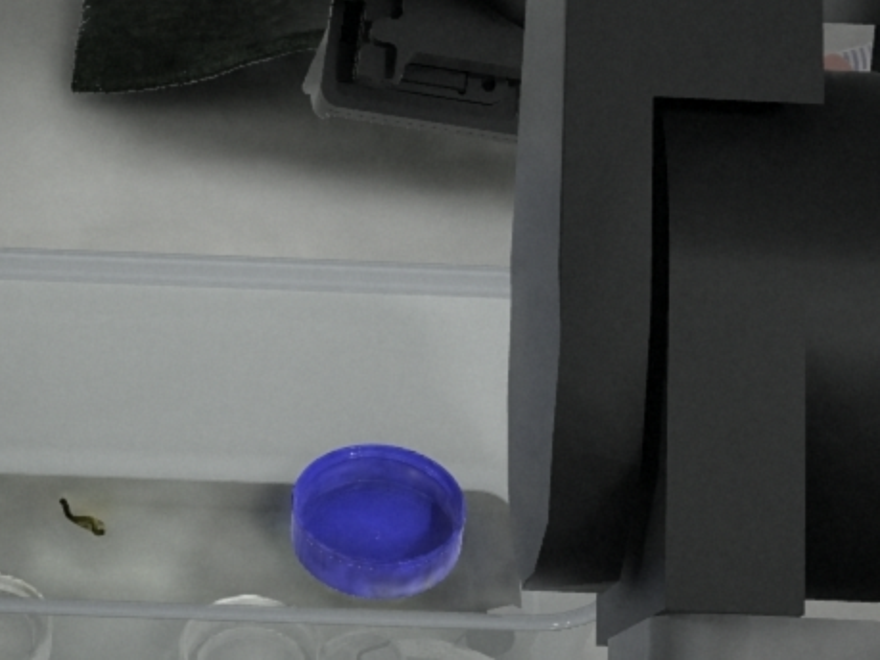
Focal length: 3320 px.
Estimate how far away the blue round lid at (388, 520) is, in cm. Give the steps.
Real size ≈ 4.0 cm
Opposite edges: (291, 520), (463, 520)
Size in the image = 463 − 291 = 172 px
Distance from the camera = focal length × real size / size in the image = 3320 × 4.0 / 172 = 77.2 cm
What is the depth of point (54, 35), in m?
0.93
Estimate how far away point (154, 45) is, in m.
0.91
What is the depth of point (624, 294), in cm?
36.0
